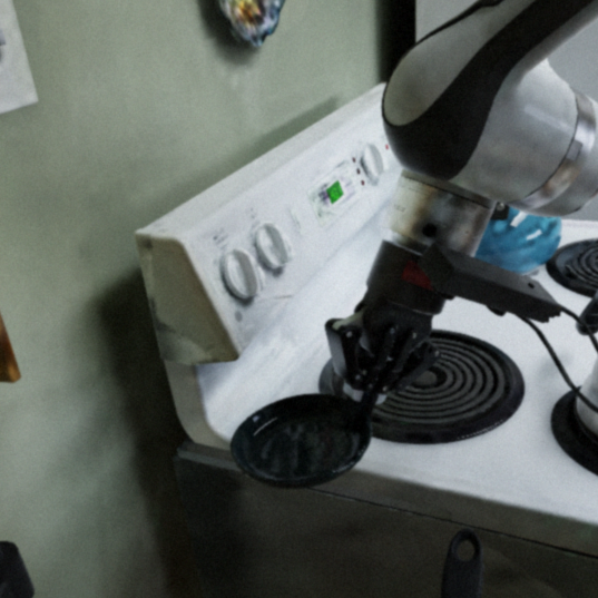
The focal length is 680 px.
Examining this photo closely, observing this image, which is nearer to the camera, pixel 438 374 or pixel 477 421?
pixel 477 421

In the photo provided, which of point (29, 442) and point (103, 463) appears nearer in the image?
point (29, 442)

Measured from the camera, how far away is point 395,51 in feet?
5.228

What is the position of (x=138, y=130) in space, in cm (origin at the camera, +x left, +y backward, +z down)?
(18.0, -77.2, -18.8)

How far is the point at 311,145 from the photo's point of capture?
0.908 metres

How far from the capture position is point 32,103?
62.7 cm

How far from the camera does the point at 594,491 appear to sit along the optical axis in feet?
2.074

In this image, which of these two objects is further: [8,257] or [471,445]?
[471,445]

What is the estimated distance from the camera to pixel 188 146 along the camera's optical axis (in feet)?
2.839

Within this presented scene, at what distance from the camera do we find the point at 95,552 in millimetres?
773

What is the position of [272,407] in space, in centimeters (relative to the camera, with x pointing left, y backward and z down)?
(2.6, -66.3, 10.7)

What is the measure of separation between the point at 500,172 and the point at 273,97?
65.7 centimetres

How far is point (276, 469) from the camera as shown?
1.969 ft

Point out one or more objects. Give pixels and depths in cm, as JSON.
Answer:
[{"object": "stove knob", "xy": [245, 278], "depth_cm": 69.3}]

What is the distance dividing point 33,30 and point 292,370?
468 millimetres

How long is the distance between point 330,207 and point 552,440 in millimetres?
404

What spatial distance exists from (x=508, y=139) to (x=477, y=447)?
36.7 centimetres

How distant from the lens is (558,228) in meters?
1.028
